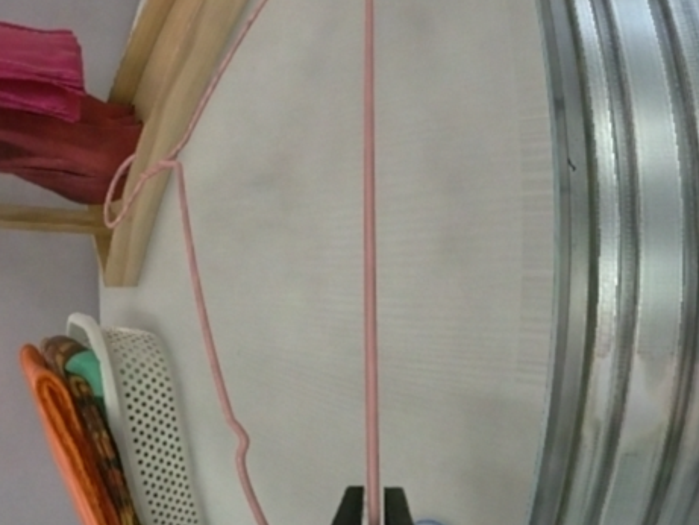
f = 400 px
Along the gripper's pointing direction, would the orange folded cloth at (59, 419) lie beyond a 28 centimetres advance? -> no
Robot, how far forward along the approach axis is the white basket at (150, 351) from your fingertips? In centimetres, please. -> The approach depth from the fingertips to the white basket is about 26.8 centimetres.
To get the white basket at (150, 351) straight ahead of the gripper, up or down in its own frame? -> For pointing at the white basket at (150, 351), the required vertical shift in the gripper's own frame is down.
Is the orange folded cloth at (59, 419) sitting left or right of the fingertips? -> Compared with the jaws, the orange folded cloth at (59, 419) is off to the left.
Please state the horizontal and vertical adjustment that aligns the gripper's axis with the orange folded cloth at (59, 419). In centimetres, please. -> Aligning the claw with the orange folded cloth at (59, 419) in the gripper frame takes 27.7 centimetres left and 6.4 centimetres down.
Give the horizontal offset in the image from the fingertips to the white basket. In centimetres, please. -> The sideways correction needed to align the end effector with the white basket is 25.0 centimetres left.
